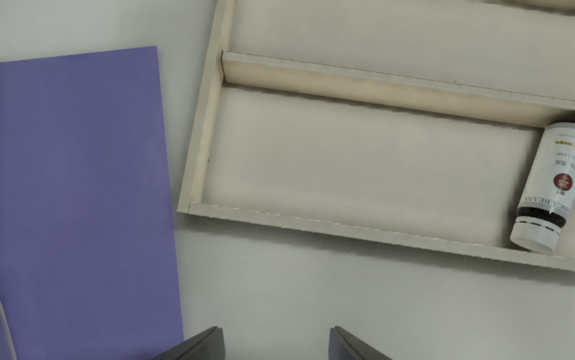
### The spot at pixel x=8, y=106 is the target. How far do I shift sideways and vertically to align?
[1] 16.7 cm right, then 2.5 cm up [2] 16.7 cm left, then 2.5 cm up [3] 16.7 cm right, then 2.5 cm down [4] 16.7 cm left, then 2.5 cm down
[2]

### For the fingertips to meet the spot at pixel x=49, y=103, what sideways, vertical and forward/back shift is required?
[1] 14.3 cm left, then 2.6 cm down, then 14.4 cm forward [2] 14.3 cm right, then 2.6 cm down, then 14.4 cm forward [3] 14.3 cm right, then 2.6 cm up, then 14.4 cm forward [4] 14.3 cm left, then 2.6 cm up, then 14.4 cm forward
[4]

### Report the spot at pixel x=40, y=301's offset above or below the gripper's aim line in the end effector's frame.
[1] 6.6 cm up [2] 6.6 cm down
[2]

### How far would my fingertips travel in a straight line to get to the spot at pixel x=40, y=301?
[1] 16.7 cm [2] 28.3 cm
[1]

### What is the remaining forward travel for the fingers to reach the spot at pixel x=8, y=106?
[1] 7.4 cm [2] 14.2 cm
[2]

